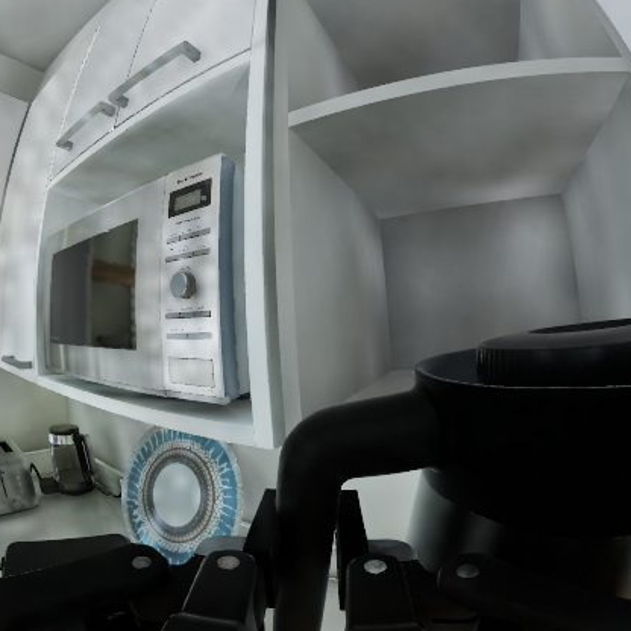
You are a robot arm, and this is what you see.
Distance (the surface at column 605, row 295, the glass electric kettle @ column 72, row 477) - 150.1 cm.
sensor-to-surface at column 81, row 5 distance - 54.5 cm.
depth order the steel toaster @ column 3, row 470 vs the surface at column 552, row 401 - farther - The steel toaster @ column 3, row 470.
